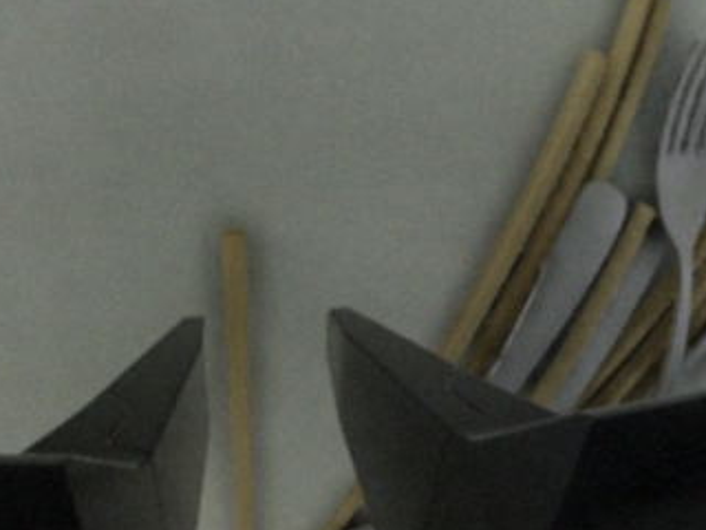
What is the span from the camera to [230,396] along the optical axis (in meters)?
0.151

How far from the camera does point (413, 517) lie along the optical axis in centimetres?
7.4

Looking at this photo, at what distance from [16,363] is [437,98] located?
13.2 cm

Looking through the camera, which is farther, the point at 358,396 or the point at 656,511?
the point at 358,396

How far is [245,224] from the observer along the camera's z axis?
0.141 metres

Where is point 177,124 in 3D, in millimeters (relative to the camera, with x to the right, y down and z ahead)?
(-40, -33, 129)

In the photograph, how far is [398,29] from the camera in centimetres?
13.2

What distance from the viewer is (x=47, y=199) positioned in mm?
128

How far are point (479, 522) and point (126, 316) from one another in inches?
4.44

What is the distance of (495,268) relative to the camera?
152mm

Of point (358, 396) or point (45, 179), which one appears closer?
point (358, 396)

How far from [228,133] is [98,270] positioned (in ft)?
0.156

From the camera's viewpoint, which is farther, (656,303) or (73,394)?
(656,303)

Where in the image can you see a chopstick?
(234, 252)

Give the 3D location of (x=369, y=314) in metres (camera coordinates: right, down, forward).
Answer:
(0.004, 0.013, 0.156)

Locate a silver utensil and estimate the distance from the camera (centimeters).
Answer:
(550, 290), 15.3 centimeters

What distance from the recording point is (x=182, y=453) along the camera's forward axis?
2.88 inches

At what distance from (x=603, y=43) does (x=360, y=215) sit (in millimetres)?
82

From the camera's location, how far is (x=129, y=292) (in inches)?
5.54
